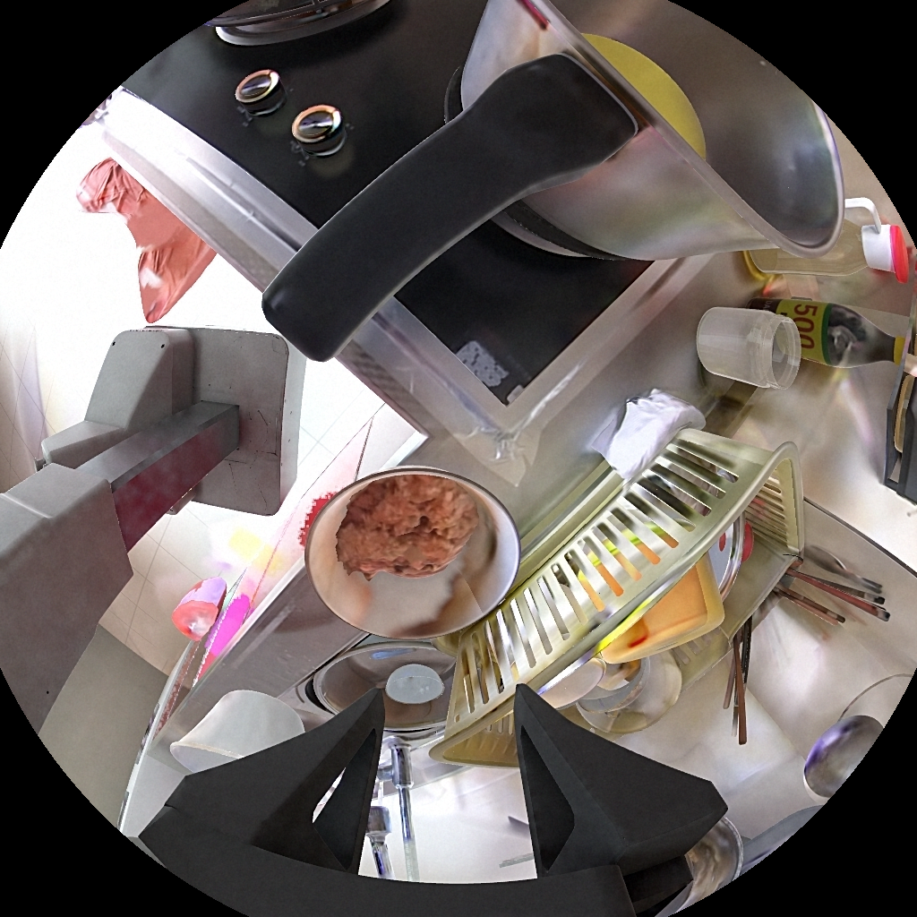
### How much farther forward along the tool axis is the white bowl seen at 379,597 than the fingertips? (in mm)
about 250 mm

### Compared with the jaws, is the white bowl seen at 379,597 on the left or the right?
left

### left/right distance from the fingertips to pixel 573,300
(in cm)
right: 11.3 cm

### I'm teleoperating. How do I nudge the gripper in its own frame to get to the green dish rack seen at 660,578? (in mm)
right: 148 mm; down: 14 mm; forward: 113 mm

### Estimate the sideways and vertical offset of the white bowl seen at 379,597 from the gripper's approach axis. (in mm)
left: 83 mm; down: 89 mm

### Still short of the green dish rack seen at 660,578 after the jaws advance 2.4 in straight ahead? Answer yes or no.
yes

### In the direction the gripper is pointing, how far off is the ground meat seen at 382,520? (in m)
about 0.219 m

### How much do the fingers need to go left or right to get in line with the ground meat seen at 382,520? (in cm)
left: 6.7 cm

